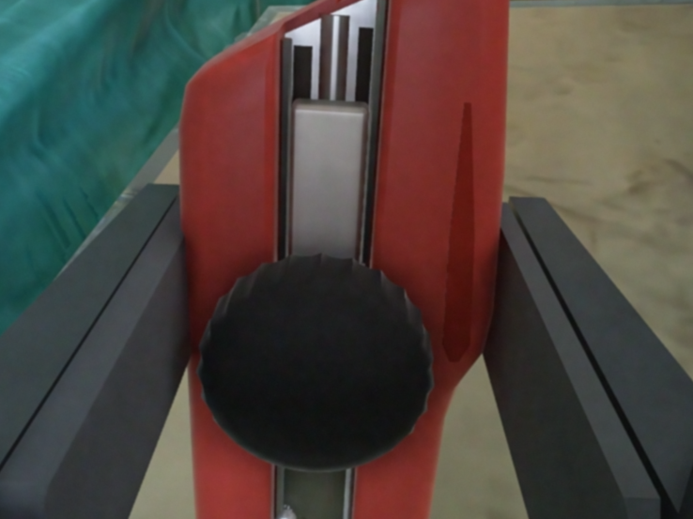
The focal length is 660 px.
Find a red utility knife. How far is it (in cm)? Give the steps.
Pixel: (382, 97)
Endpoints: (180, 225), (500, 225)
Size in pixels = 500 - 180 = 320 px
Real size ≈ 3.1 cm
Depth = focal length · real size / size in pixels = 660 · 3.1 / 320 = 6.4 cm
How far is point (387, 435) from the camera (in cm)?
6.1
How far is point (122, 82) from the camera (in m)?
0.67
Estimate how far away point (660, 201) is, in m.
0.42
